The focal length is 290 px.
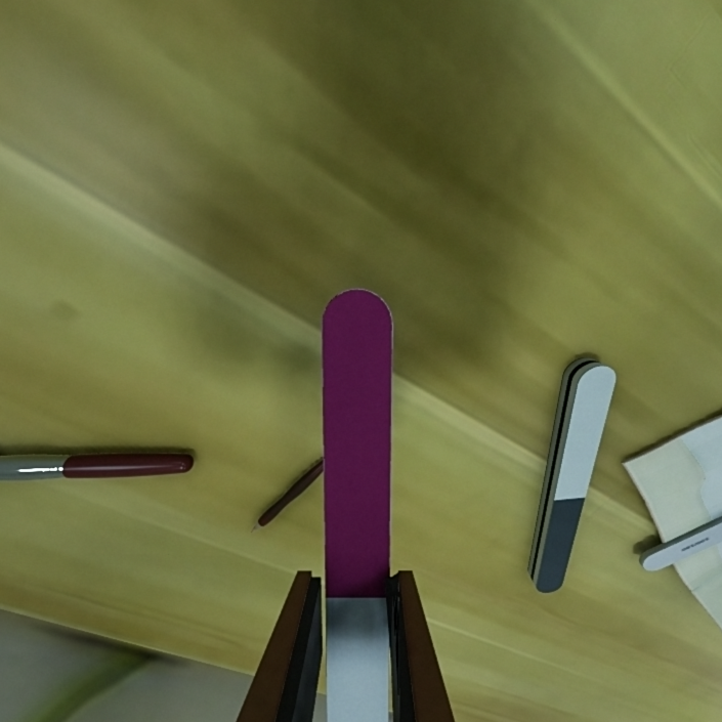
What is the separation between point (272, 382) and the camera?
0.514 ft

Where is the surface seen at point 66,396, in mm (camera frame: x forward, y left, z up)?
(160, 157, -19)

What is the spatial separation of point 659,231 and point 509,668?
1.230 feet

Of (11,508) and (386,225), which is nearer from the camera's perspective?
(386,225)

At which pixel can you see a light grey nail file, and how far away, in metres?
(685, 543), 0.188 metres

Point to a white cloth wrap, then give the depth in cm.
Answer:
[666, 476], 17.0 cm

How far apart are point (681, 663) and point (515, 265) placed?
0.432 meters

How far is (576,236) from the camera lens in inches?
5.12

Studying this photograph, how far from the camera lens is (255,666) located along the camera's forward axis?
0.258m

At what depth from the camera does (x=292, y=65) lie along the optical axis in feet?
0.363

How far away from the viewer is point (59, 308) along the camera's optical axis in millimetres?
143

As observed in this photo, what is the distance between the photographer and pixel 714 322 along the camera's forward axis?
0.144 metres

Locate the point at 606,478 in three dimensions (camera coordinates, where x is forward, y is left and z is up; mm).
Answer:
(181, -160, -76)

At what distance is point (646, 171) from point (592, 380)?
0.092 metres

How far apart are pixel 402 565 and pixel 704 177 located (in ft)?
0.892

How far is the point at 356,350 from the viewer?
8.1 cm

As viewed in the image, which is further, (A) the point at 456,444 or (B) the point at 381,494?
(A) the point at 456,444

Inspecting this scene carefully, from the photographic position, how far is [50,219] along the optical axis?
0.130m

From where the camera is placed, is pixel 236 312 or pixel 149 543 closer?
pixel 236 312
